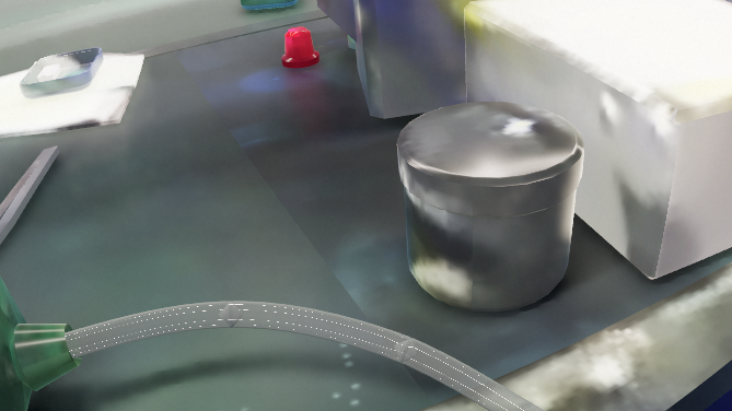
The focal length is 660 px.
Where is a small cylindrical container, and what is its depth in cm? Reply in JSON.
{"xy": [472, 215], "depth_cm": 13.0}
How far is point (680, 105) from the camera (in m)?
0.127
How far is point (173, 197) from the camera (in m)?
0.203
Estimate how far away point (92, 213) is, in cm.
19.8
